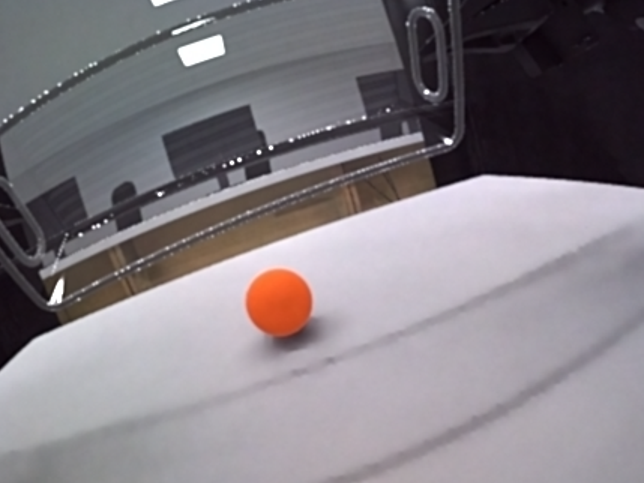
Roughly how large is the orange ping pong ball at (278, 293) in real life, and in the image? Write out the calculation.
Actual size ≈ 3.8 cm
Edges: (278, 268), (278, 335)
Apparent size = 335 − 268 = 67 px
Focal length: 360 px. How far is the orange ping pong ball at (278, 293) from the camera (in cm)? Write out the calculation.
Depth = focal length × actual size / apparent size = 360 × 3.8 / 67 = 20.4 cm
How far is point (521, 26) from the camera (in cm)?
16.1
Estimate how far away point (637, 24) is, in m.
0.171
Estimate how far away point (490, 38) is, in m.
0.199
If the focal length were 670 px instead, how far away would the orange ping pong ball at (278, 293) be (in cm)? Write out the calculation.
Depth = focal length × actual size / apparent size = 670 × 3.8 / 67 = 38.0 cm
